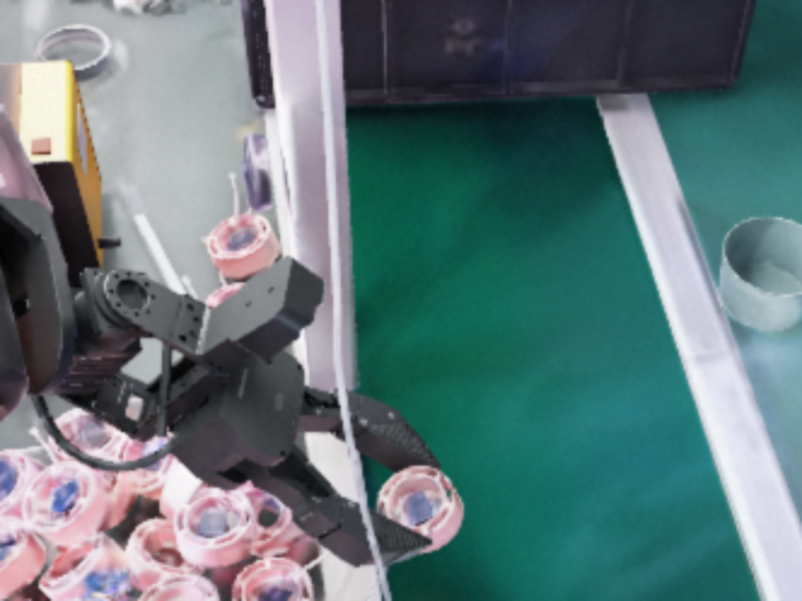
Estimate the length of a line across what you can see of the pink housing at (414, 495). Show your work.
True span: about 6.1 cm
Edges: (391, 475), (456, 532)
Apparent span = sqrt((456 - 391)^2 + (532 - 475)^2) = 86 px
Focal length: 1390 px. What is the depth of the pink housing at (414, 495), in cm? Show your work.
Depth = focal length * true span / apparent span = 1390 * 6.1 / 86 = 98.6 cm
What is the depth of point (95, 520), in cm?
96.8
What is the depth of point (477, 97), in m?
1.36
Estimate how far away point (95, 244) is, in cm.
114.0
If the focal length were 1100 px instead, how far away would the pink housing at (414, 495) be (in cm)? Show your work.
Depth = focal length * true span / apparent span = 1100 * 6.1 / 86 = 78.0 cm
